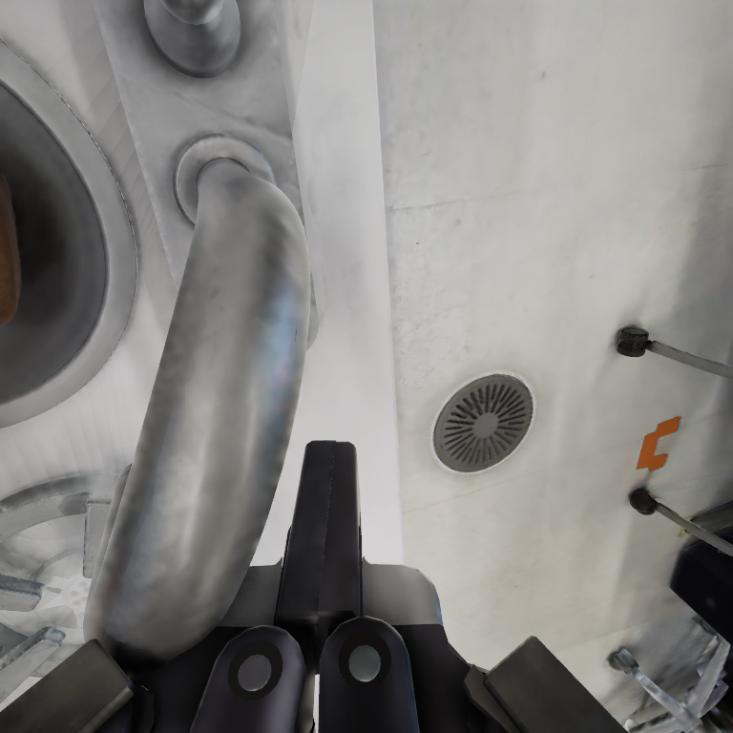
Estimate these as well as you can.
Question: Estimate the distance that separates the faucet located at [147, 567] and pixel [125, 43].
a) 167 millimeters b) 86 millimeters c) 44 millimeters
Answer: a) 167 millimeters

Question: Determine whether pixel [172, 322] is positioned farther from the camera than pixel [184, 14].
a) Yes b) No
Answer: b) No

Question: Let me know whether pixel [58, 574] is farther from the camera than 490 millimeters.
a) No b) Yes
Answer: a) No

Question: whether the faucet located at [147, 567] is farther from the viewer than pixel [128, 219]
a) Yes b) No
Answer: b) No

Question: Okay, pixel [375, 613] versus pixel [174, 222]: which one's closer to the camera?
a) pixel [174, 222] b) pixel [375, 613]
Answer: b) pixel [375, 613]

Question: Depth to pixel [125, 43], please.
a) 147 millimeters b) 31 millimeters c) 67 millimeters d) 14 millimeters
Answer: a) 147 millimeters

